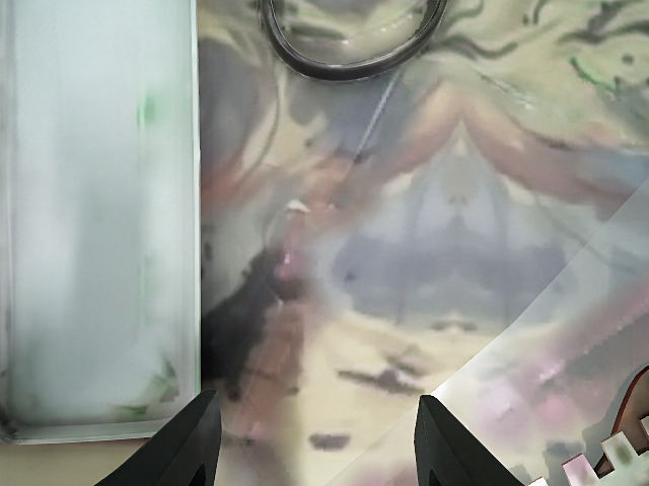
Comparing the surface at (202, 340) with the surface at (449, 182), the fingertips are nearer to the surface at (202, 340).
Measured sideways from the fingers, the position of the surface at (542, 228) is nine centimetres right.
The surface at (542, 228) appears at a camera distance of twenty centimetres.
